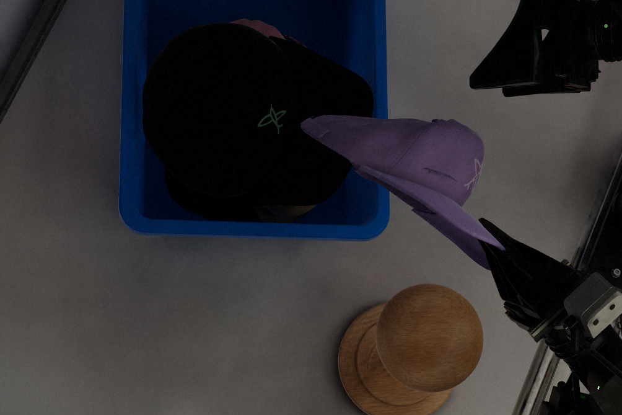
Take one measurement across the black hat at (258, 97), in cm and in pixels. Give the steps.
Actual size ≈ 19.8 cm
Edges: (224, 197), (279, 37)
Apparent size = √((279 − 224)² + (197 − 37)²) = 169 px
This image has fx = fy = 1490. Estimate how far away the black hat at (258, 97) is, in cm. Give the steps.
Distance from the camera = focal length × actual size / apparent size = 1490 × 19.8 / 169 = 174.6 cm
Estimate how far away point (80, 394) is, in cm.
172.9
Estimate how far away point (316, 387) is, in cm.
178.6
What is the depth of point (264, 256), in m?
1.813
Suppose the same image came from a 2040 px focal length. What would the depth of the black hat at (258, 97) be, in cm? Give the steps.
Distance from the camera = focal length × actual size / apparent size = 2040 × 19.8 / 169 = 239.0 cm
